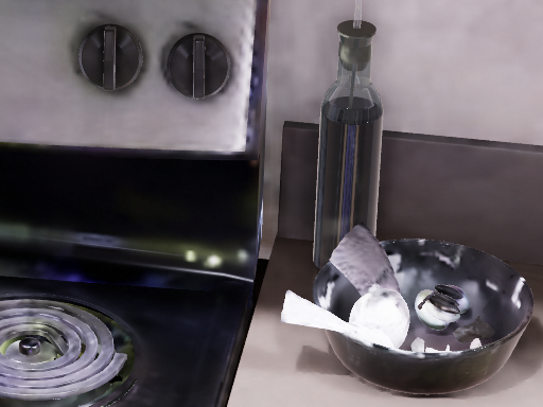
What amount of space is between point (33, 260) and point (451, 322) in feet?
1.165

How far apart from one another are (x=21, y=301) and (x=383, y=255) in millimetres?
296

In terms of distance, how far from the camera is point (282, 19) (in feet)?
7.426

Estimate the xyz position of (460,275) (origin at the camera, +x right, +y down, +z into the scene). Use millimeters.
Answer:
(155, 59, 2239)

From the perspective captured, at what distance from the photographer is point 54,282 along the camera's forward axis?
7.440 feet

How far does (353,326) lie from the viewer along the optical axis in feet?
6.999

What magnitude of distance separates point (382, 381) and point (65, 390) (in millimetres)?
247

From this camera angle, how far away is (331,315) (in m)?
2.127

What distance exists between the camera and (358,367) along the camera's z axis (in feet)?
7.003

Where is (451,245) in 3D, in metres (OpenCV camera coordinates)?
(0.147, 0.034, 2.239)

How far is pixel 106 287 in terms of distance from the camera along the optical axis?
2.263 metres

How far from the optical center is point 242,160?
2.240 metres

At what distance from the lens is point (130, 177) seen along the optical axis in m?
2.261

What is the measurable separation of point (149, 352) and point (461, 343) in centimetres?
25.1

